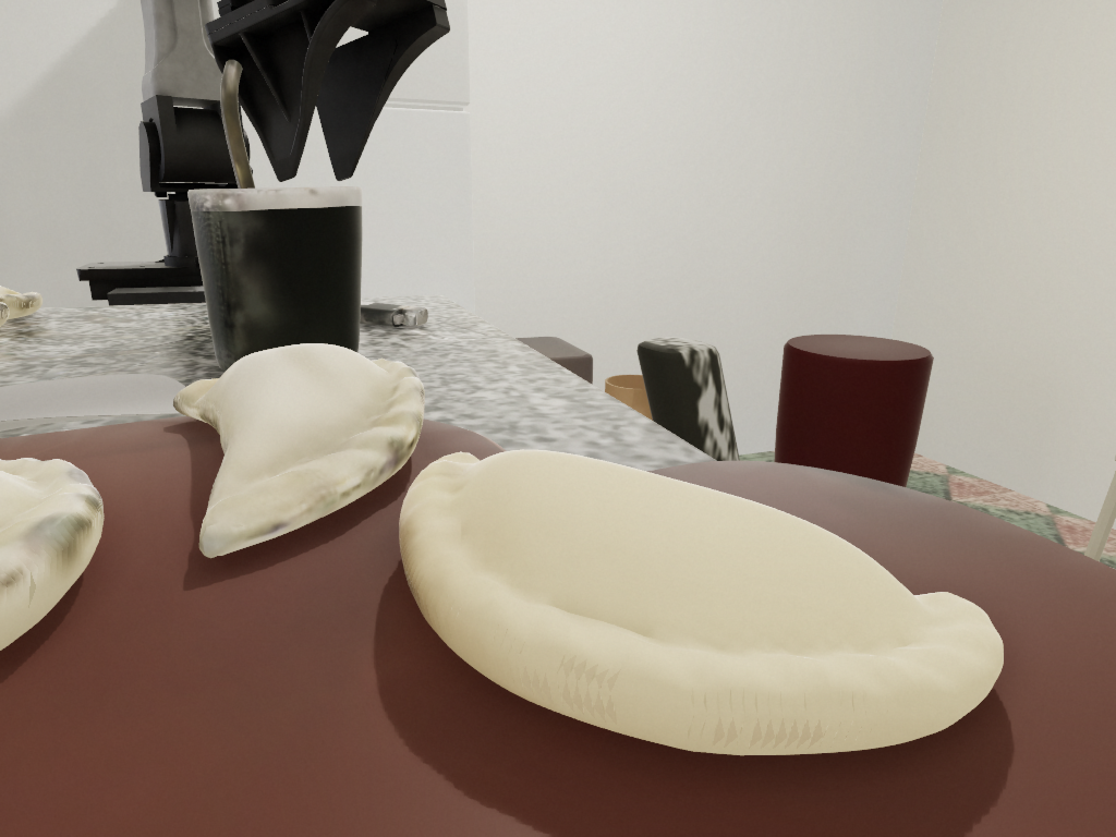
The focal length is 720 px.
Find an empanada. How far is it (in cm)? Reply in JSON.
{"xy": [819, 665], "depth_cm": 8.0}
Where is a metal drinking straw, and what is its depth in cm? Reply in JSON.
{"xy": [242, 177], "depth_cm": 34.6}
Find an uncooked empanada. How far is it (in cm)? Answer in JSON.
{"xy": [291, 423], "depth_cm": 15.0}
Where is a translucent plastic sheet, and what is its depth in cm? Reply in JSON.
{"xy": [65, 395], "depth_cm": 26.2}
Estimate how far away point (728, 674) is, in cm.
7.9
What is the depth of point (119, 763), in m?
0.085
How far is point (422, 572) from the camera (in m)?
0.100
